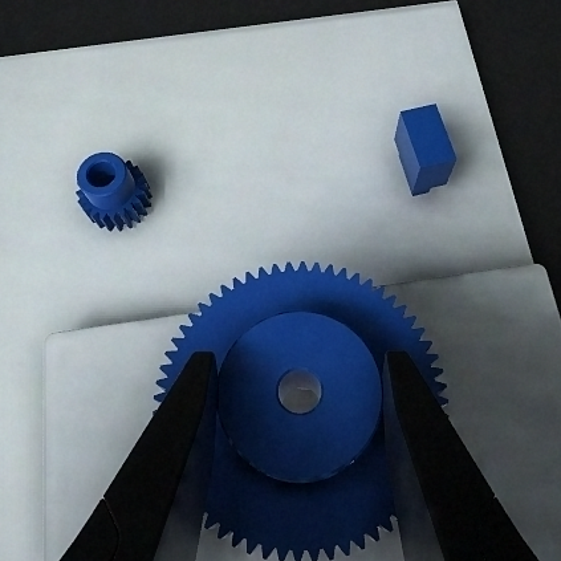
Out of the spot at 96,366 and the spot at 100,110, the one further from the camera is the spot at 100,110.
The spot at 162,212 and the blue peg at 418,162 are 0.086 m apart.
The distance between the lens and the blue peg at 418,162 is 0.196 m.
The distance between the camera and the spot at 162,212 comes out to 0.222 m.
